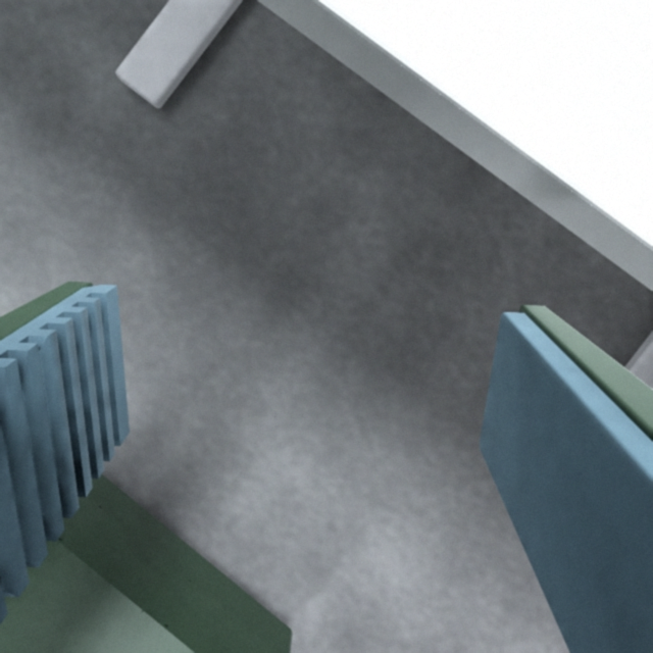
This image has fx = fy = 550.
Input: Straight-line distance, gripper fingertips to the point at x=520, y=73? Answer in a sentence.
Output: Measured from the fingertips, the point at x=520, y=73 is 4.4 inches away.
Input: in the cam frame, jaws up or down toward the point at x=586, y=74
Answer in a sentence.
Output: In image space, the end effector points at the point at x=586, y=74 after moving up.
Input: Sideways and up-down adjustment to point the claw at the point at x=608, y=207? Answer in a sentence.
Output: The end effector points straight at the point at x=608, y=207 after shifting 3.0 inches to the right and 0.6 inches up.
Input: Is the point at x=586, y=74 further left than the gripper is? Return a boolean.
Output: False
Input: How far forward along the approach axis does the point at x=586, y=74 sit relative to the gripper's fingertips? Answer in a sentence.
Output: Looking down the gripper's axis, the fingertips are behind the point at x=586, y=74 by 3.4 inches.
Input: Robot, how far forward along the tool axis is the point at x=608, y=207 from your fingertips? Answer in a sentence.
Output: The fingertips would come level with the point at x=608, y=207 after a forward move of 2.9 inches.
